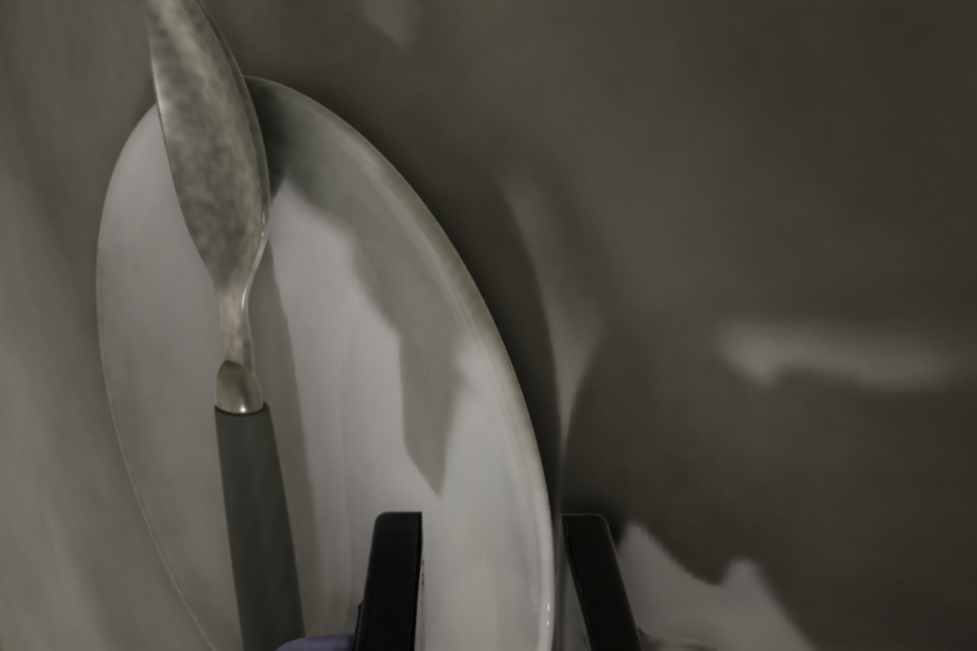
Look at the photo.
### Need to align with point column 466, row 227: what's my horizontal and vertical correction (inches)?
left 0.1, up 1.9

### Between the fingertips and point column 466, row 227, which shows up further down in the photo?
the fingertips

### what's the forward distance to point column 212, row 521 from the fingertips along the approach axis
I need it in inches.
2.7

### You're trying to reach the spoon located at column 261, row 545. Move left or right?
left

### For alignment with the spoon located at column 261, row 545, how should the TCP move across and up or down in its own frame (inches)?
left 1.6, down 0.5

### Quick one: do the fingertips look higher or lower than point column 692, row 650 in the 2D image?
higher

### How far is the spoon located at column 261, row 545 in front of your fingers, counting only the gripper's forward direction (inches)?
1.0

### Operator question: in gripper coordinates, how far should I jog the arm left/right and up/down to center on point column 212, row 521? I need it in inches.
left 2.5, down 1.3

